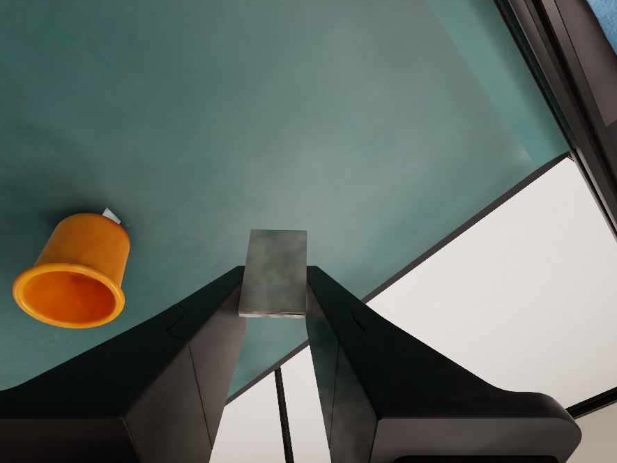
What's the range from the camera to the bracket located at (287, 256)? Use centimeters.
about 10.9 centimeters
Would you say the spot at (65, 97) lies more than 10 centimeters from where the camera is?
yes
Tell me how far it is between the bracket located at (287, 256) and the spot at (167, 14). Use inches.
about 6.1 inches
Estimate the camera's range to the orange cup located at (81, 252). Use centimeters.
about 21.1 centimeters
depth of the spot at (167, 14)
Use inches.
about 7.2 inches
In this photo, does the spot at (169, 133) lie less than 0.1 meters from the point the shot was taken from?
no
